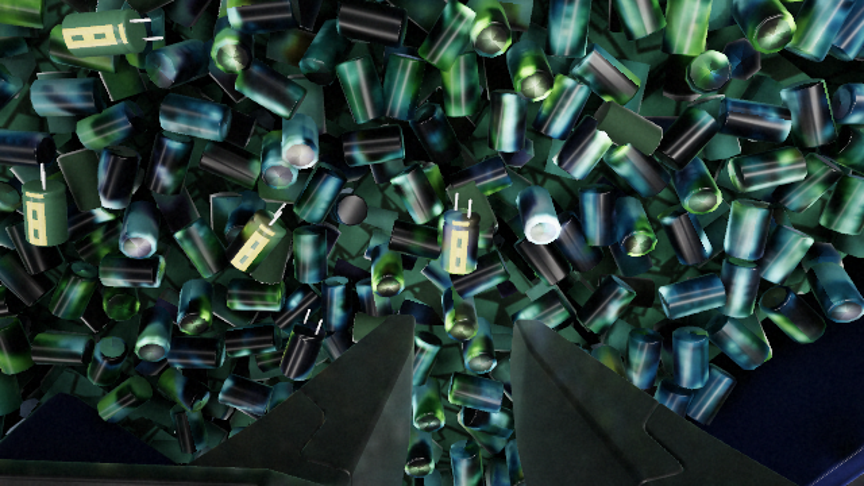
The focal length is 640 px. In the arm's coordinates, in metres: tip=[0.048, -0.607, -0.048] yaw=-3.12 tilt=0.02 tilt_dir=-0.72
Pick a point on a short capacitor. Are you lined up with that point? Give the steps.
Short capacitor: at (456, 258)
Spot straight below the gripper: (457, 268)
Error right in the image ≈ -0.001 m
Error up in the image ≈ 0.002 m
Image right, in the arm's axes = (cos(yaw), sin(yaw)) = (cos(-3.12), sin(-3.12)) = (-1.000, -0.022)
Image up, in the arm's axes = (-sin(yaw), cos(yaw)) = (0.022, -1.000)
Move = error right × image right + error up × image up = -0.001 × (-1.000, -0.022) + 0.002 × (0.022, -1.000) = (0.001, -0.002) m
Goal = tip + move = (0.048, -0.607) + (0.001, -0.002) = (0.049, -0.609) m
Distance to move = √(0.001² + (-0.002)²) = 0.002 m
Lined up (within 0.02 m)? 0.002 < 0.02, so yes
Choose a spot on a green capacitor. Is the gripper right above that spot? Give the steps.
Green capacitor: at (38, 226)
Spot straight below the gripper: (457, 268)
Error right in the image ≈ -0.093 m
Error up in the image ≈ 0.006 m
Image right, in the arm's axes = (cos(yaw), sin(yaw)) = (cos(-3.12), sin(-3.12)) = (-1.000, -0.022)
Image up, in the arm's axes = (-sin(yaw), cos(yaw)) = (0.022, -1.000)
Move = error right × image right + error up × image up = -0.093 × (-1.000, -0.022) + 0.006 × (0.022, -1.000) = (0.093, -0.004) m
Goal = tip + move = (0.048, -0.607) + (0.093, -0.004) = (0.141, -0.611) m
Distance to move = √(0.093² + (-0.004)²) = 0.093 m
Lined up (within 0.02 m)? 0.093 ≥ 0.02, so no
